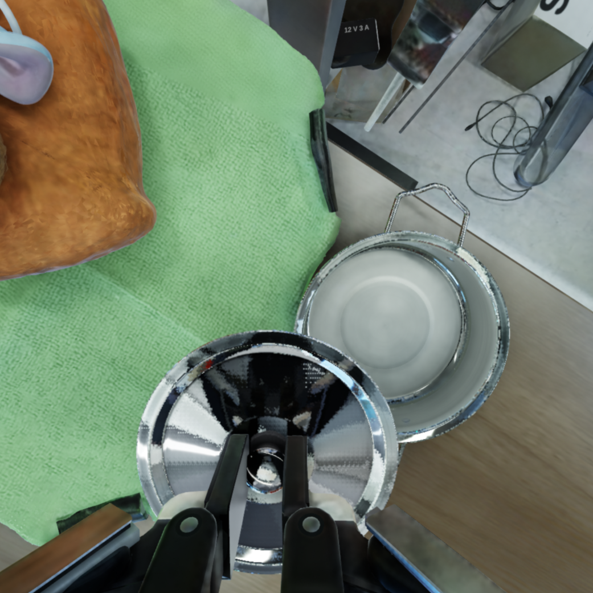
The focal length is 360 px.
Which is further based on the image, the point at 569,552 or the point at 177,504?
the point at 569,552

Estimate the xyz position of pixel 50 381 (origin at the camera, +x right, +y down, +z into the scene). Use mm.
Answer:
(-131, 45, 195)

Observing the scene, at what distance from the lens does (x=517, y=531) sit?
21.7 cm

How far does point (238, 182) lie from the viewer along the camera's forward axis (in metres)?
0.180

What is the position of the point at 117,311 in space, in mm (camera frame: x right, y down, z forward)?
(-94, 7, 189)

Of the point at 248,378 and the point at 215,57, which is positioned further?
the point at 215,57

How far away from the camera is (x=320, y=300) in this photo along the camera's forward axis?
0.630 feet

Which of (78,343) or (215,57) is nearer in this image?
(215,57)

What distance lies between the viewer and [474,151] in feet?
2.778

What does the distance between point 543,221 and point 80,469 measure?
102.8cm

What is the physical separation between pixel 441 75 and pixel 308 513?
3.239ft

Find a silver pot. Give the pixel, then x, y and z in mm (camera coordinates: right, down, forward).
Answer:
[460,330], at (89, 18, 196)

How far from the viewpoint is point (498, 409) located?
20.5 centimetres

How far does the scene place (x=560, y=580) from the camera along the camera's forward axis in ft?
0.729

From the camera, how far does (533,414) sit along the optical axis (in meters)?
0.205

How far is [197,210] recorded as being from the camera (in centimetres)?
18.2

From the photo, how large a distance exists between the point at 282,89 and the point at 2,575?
190 mm

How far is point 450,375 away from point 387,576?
13.7cm
